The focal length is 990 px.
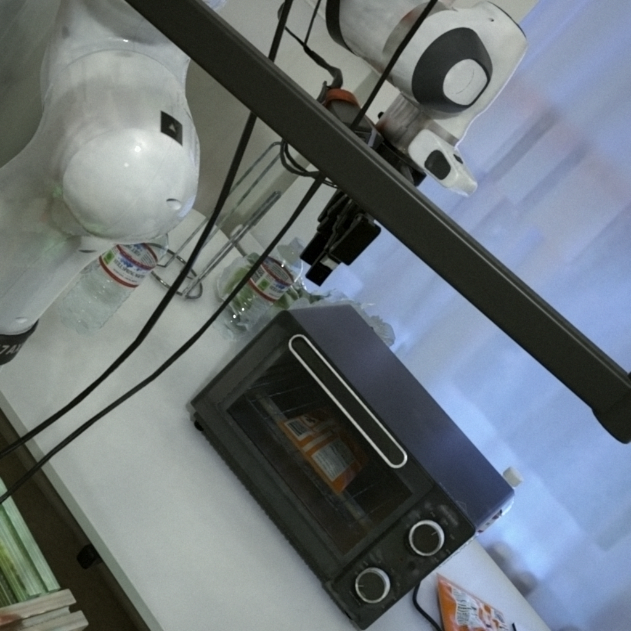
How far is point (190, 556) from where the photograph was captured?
1.10m

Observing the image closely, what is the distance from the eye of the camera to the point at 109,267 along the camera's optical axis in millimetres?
1226

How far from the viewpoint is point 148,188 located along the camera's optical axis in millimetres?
669

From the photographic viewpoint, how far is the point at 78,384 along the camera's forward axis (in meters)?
1.19

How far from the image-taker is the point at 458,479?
123.2cm

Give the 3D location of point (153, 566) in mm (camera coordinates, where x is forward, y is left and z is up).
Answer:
(1045, 170, -264)

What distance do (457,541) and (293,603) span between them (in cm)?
20.6

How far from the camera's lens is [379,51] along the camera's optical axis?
999mm

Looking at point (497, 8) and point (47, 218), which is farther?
point (497, 8)

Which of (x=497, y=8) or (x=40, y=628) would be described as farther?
(x=497, y=8)

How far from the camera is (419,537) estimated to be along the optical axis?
1.16 meters

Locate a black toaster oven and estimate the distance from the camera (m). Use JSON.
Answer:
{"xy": [320, 466], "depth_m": 1.228}

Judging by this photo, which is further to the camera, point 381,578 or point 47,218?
point 381,578

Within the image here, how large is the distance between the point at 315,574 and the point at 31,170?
0.72 meters

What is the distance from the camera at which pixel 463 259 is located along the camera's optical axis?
521 millimetres

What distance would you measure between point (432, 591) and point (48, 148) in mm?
965

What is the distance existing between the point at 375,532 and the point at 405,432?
12.6cm

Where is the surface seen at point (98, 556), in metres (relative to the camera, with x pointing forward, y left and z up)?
(1.027, 0.224, -0.249)

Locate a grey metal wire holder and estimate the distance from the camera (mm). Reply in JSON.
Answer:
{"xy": [178, 293], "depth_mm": 1539}
